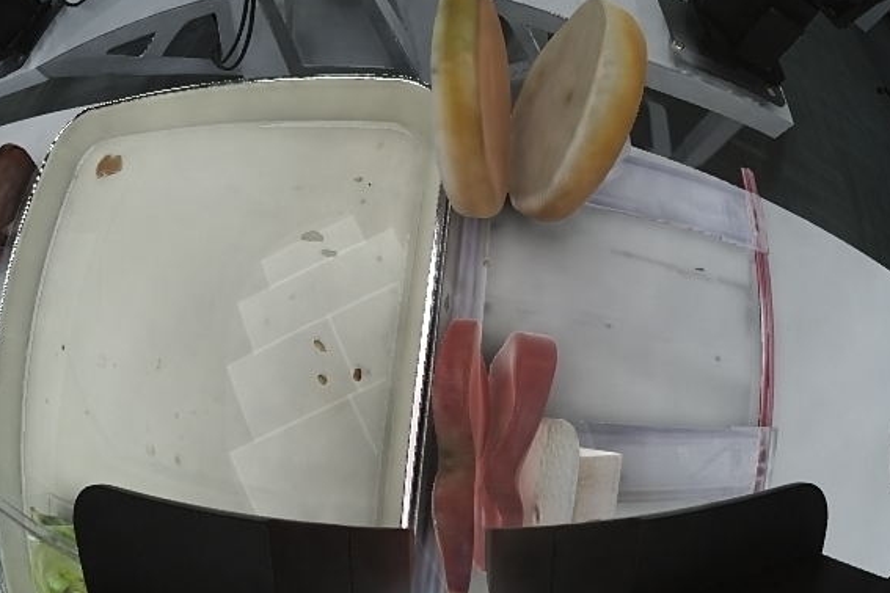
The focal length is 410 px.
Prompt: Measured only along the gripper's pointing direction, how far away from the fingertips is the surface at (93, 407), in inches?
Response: About 2.2 in

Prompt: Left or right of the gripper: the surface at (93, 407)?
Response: Left

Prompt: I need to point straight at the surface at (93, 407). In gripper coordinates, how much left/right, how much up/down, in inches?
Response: Left: 7.3 in, up: 0.9 in

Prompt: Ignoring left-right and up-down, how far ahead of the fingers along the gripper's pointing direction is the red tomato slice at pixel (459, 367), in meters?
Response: About 0.010 m

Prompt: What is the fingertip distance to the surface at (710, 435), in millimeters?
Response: About 142 mm

